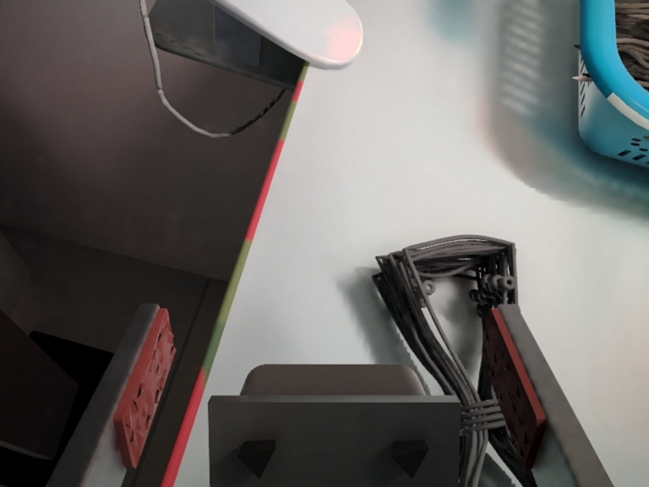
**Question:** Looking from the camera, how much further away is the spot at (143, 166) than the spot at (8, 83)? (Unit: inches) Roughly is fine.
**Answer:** My estimate is 4 inches.

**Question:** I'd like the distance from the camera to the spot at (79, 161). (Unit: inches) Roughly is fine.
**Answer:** Its depth is about 30 inches.

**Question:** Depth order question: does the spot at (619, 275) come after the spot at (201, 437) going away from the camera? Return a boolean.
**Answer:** true

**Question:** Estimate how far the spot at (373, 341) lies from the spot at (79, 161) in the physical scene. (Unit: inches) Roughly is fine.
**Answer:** My estimate is 25 inches.

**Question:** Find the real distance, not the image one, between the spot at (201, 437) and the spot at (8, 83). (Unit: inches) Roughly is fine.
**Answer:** ~23 inches

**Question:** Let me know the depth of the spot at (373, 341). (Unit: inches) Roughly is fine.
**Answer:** It's about 9 inches away.

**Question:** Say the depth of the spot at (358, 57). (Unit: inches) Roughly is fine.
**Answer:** 12 inches from the camera.

